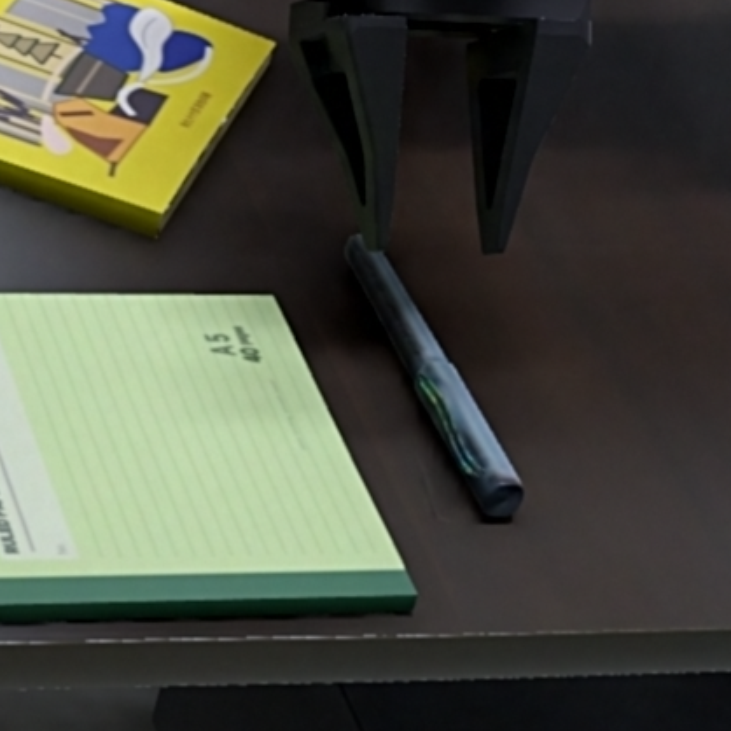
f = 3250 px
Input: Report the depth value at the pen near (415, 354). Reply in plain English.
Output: The camera sees the pen near (415, 354) at a depth of 1.063 m.
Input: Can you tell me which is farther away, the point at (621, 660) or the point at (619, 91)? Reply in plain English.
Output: Seen from the camera, of the point at (621, 660) and the point at (619, 91) the further one is the point at (619, 91).
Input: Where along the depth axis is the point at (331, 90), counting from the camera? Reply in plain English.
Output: From the viewpoint of this photo, the point at (331, 90) is 1.065 m away.
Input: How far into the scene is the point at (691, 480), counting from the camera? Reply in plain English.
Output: The distance between the lens and the point at (691, 480) is 1.065 m.
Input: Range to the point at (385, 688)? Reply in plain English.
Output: Relative to the camera, the point at (385, 688) sits at a depth of 1.728 m.
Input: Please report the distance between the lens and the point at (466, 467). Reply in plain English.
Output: The point at (466, 467) has a depth from the camera of 1.013 m.
